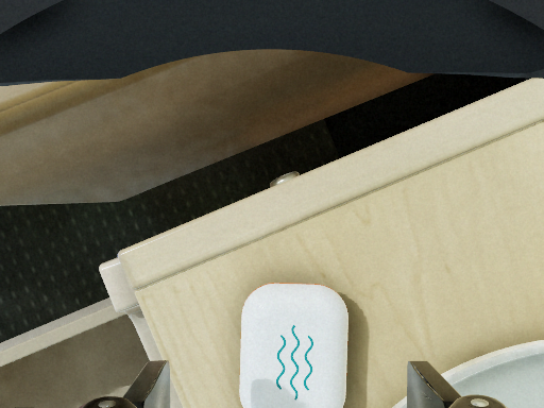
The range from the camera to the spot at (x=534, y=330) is 24 cm.
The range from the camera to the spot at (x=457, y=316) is 24 cm.
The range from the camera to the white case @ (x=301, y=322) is 21 cm.
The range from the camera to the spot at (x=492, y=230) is 24 cm.
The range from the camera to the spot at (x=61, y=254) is 96 cm.
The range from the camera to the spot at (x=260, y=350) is 21 cm.
